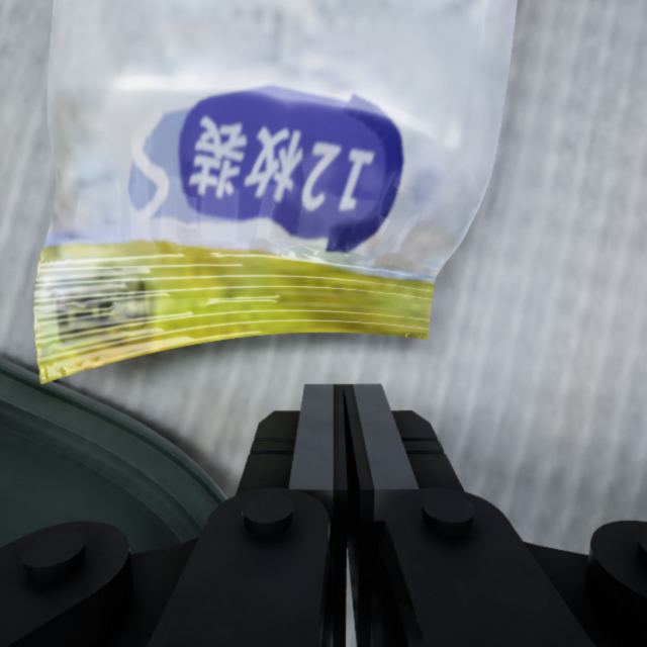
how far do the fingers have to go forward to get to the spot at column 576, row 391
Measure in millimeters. 50 millimeters
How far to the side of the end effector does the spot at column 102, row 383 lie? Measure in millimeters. 62 millimeters to the left
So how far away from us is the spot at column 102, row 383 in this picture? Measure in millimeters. 142 millimeters
